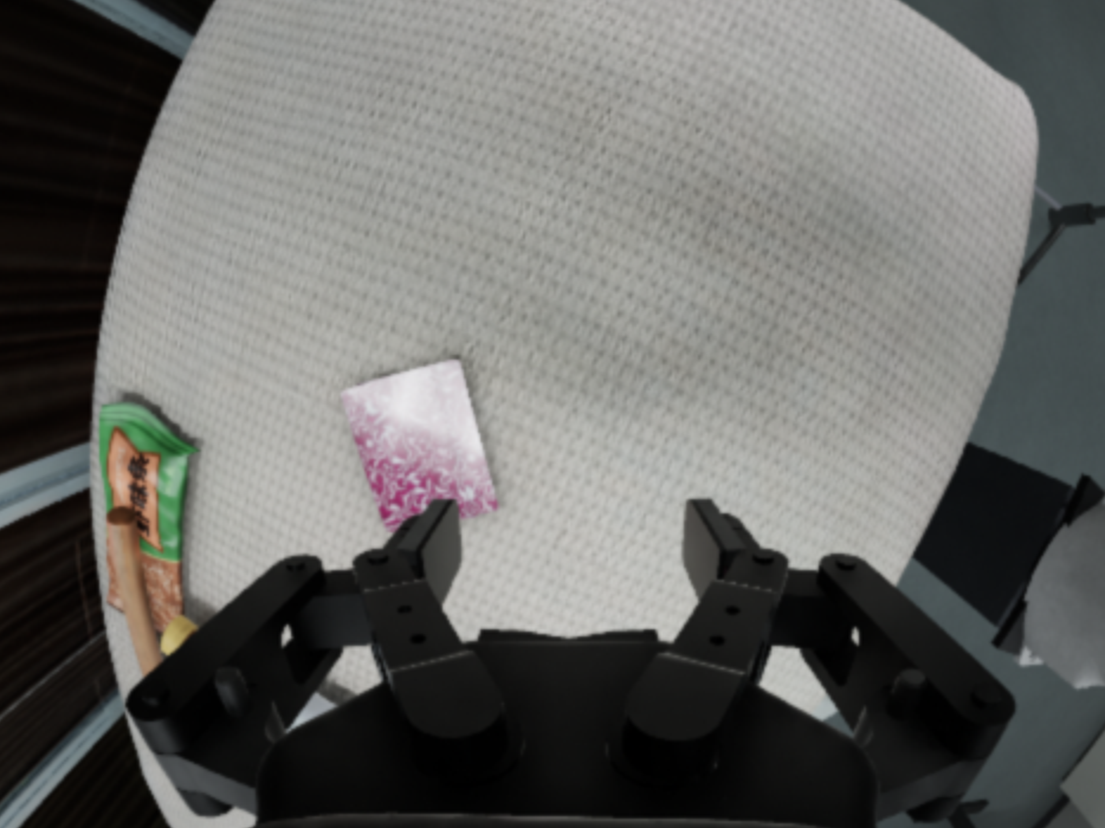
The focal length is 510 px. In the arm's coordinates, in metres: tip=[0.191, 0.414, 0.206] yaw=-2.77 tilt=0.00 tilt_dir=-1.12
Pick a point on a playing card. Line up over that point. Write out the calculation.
Playing card: at (476, 467)
Going straight down, the gripper lands at: (573, 431)
Offset right in the image ≈ -0.053 m
Offset up in the image ≈ -0.018 m
Image right, in the arm's axes = (cos(yaw), sin(yaw)) = (cos(-2.77), sin(-2.77)) = (-0.932, -0.363)
Image up, in the arm's axes = (-sin(yaw), cos(yaw)) = (0.363, -0.932)
Move = offset right × image right + offset up × image up = -0.053 × (-0.932, -0.363) + (-0.018) × (0.363, -0.932) = (0.043, 0.036) m
New position = tip + move = (0.191, 0.414) + (0.043, 0.036) = (0.234, 0.450) m
Distance to move = √(0.043² + 0.036²) = 0.056 m
Lined up to begin with (within 0.02 m)? 0.056 ≥ 0.02, so no
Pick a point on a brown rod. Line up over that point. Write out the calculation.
Brown rod: at (117, 524)
Going straight down, the gripper lands at: (573, 431)
Offset right in the image ≈ -0.316 m
Offset up in the image ≈ -0.057 m
Image right, in the arm's axes = (cos(yaw), sin(yaw)) = (cos(-2.77), sin(-2.77)) = (-0.932, -0.363)
Image up, in the arm's axes = (-sin(yaw), cos(yaw)) = (0.363, -0.932)
Move = offset right × image right + offset up × image up = -0.316 × (-0.932, -0.363) + (-0.057) × (0.363, -0.932) = (0.274, 0.168) m
New position = tip + move = (0.191, 0.414) + (0.274, 0.168) = (0.465, 0.582) m
Distance to move = √(0.274² + 0.168²) = 0.321 m
Lined up to begin with (within 0.02 m)? 0.321 ≥ 0.02, so no
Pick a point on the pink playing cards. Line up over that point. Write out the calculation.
Pink playing cards: at (375, 410)
Going straight down, the gripper lands at: (573, 431)
Offset right in the image ≈ -0.108 m
Offset up in the image ≈ 0.014 m
Image right, in the arm's axes = (cos(yaw), sin(yaw)) = (cos(-2.77), sin(-2.77)) = (-0.932, -0.363)
Image up, in the arm's axes = (-sin(yaw), cos(yaw)) = (0.363, -0.932)
Move = offset right × image right + offset up × image up = -0.108 × (-0.932, -0.363) + 0.014 × (0.363, -0.932) = (0.106, 0.026) m
New position = tip + move = (0.191, 0.414) + (0.106, 0.026) = (0.297, 0.440) m
Distance to move = √(0.106² + 0.026²) = 0.109 m
Lined up to begin with (within 0.02 m)? 0.109 ≥ 0.02, so no
